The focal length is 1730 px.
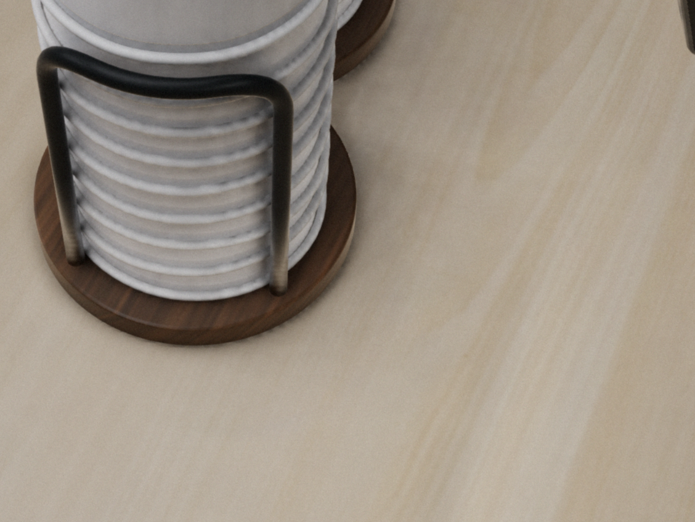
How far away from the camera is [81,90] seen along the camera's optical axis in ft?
1.63

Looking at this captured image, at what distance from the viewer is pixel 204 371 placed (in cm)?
56.8

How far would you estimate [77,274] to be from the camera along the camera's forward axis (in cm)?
57.2

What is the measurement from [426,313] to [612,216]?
78 mm

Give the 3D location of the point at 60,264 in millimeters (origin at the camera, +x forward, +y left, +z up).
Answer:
(574, 95, -1)

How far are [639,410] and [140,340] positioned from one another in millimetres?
166

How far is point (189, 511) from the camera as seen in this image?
1.777ft

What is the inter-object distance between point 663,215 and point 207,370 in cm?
17.1

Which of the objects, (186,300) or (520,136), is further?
(520,136)

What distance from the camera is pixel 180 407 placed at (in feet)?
1.84

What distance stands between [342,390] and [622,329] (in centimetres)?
9.8

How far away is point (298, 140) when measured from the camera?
1.730ft

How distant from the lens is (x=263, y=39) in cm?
46.8

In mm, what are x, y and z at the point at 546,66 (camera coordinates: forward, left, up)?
(643, -74, 72)

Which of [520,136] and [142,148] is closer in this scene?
[142,148]

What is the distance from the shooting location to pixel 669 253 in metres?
0.60

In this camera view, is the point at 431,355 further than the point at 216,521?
Yes
